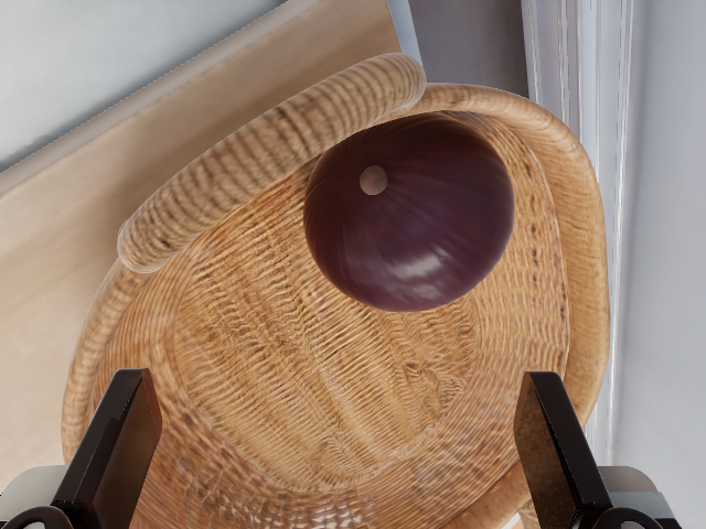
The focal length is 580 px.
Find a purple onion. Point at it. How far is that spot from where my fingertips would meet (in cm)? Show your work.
Where the fingertips would meet: at (337, 354), depth ~ 15.5 cm
Purple onion: at (416, 230), depth ~ 21.4 cm
Forward = object depth - fingertip depth = 21.4 - 15.5 = 5.9 cm
Right of the fingertips ~ 2.8 cm
Down from the fingertips ~ -3.6 cm
Distance = sqrt(forward**2 + right**2 + down**2) = sqrt(5.9**2 + 2.8**2 + (-3.6)**2) = 7.5 cm
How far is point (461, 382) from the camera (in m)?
0.424
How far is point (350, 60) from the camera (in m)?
0.259
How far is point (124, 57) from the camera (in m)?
0.233
